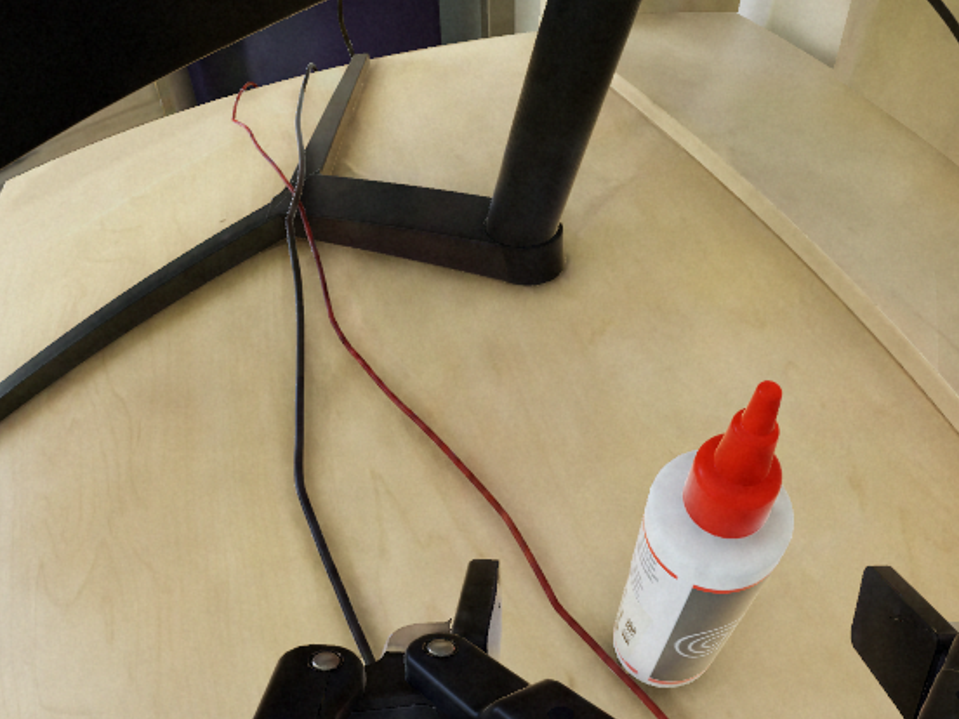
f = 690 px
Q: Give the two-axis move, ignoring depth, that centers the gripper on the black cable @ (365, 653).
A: left 104 mm and down 67 mm
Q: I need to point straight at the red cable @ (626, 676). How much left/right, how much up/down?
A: left 4 mm and down 73 mm
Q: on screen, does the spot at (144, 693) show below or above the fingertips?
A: below
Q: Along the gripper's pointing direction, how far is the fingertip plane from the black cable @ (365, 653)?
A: 68 mm
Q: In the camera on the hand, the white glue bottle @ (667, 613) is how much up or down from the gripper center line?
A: down 24 mm
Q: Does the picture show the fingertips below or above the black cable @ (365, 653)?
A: above
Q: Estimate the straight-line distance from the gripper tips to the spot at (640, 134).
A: 441 mm
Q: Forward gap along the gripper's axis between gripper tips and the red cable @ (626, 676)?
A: 66 mm
